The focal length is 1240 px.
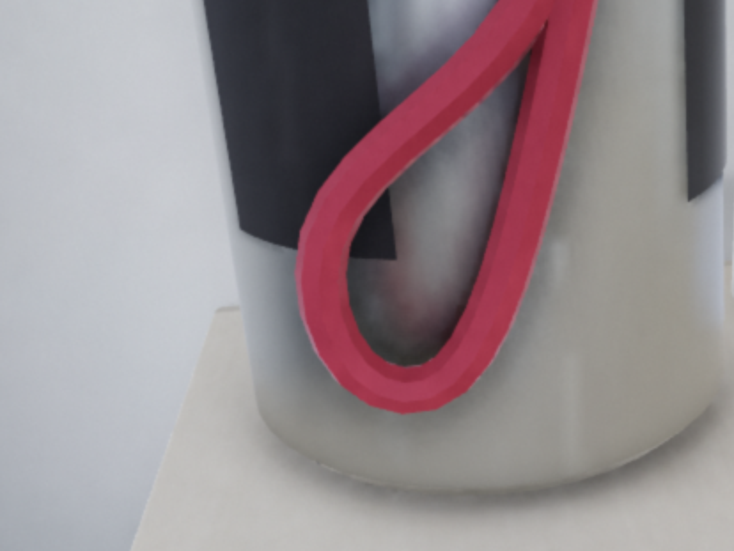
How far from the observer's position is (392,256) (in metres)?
0.182

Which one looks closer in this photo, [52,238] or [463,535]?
[463,535]

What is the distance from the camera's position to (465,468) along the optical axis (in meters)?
0.194

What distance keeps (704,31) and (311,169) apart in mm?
63

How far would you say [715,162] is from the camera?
0.196m

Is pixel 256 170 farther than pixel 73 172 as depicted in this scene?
No

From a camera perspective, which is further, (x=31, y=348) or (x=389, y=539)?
(x=31, y=348)

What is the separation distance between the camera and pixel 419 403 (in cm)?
17.7

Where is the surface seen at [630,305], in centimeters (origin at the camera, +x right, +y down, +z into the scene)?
(4.0, 0.5, 18.9)

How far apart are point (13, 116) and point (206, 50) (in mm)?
93

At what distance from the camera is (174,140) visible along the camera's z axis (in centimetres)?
27.3

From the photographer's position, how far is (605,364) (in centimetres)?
19.0

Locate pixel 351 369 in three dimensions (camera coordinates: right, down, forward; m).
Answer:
(-0.002, 0.013, 0.175)

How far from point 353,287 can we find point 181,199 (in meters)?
0.100

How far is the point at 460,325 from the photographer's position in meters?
0.175

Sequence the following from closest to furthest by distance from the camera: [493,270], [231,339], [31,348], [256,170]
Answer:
[493,270], [256,170], [231,339], [31,348]

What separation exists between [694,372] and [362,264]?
0.060m

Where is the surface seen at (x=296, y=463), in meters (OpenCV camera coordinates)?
(-0.012, 0.033, 0.217)

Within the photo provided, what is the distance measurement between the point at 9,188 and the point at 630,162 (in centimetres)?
15.4

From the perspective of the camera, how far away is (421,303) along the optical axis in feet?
0.605

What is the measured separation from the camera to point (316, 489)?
0.682 ft

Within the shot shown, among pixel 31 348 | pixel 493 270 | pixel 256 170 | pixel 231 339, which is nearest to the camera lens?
pixel 493 270
